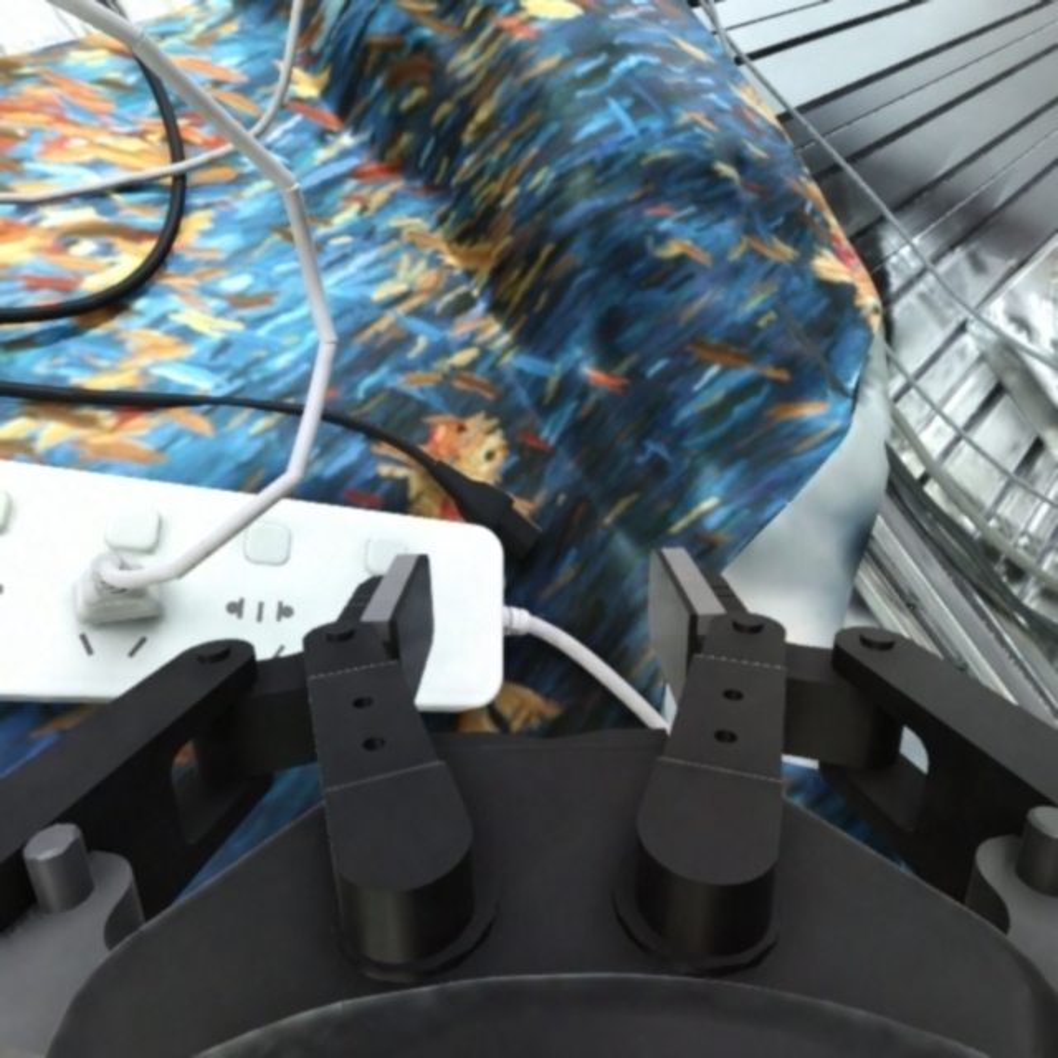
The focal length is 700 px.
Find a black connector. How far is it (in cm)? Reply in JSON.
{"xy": [471, 506], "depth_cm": 30.2}
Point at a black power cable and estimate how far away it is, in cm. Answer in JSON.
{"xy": [128, 286], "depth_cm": 27.6}
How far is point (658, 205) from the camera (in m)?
0.319
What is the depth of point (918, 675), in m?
0.098
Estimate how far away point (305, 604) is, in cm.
24.6
